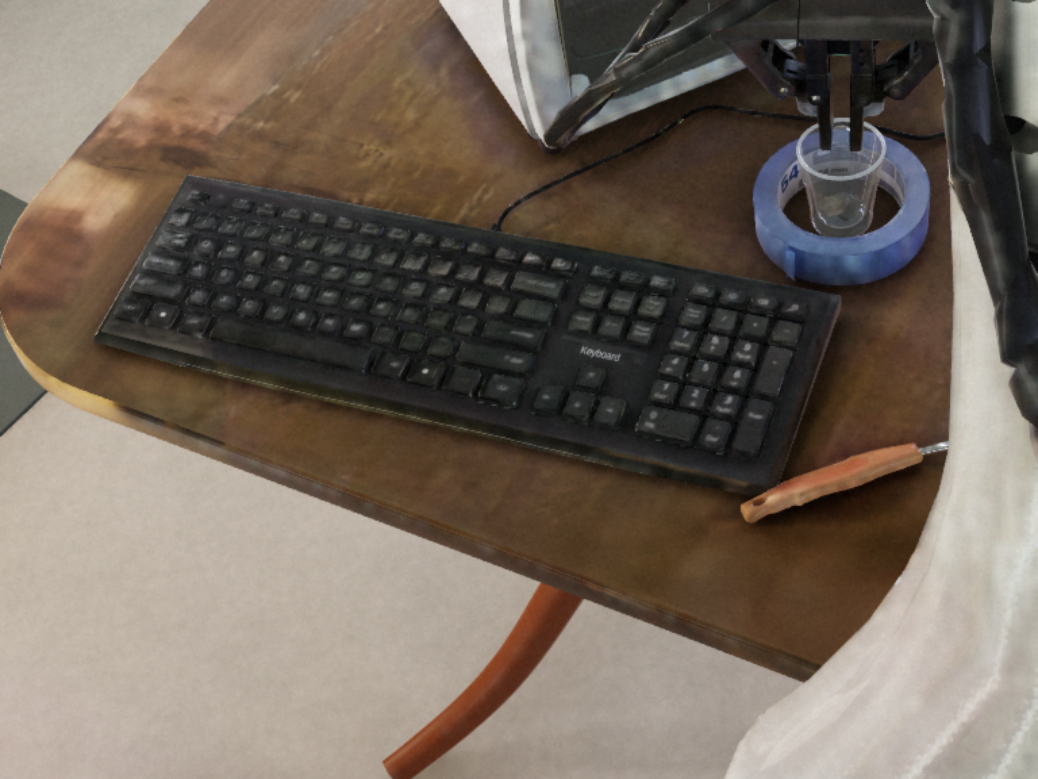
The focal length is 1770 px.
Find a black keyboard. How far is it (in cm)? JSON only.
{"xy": [742, 386], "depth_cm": 100.9}
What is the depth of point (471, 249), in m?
1.105
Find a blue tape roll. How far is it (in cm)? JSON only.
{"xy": [892, 245], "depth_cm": 105.0}
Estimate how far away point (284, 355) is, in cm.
108.8
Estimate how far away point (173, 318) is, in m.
1.118
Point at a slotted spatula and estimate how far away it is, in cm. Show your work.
Position in the image: (785, 498)
Edge pixels: (742, 512), (917, 448)
Span in pixels = √((917 - 742)² + (512 - 448)²) = 186 px
True span ≈ 10.3 cm
Depth = focal length × true span / span in pixels = 1770 × 10.3 / 186 = 98.0 cm
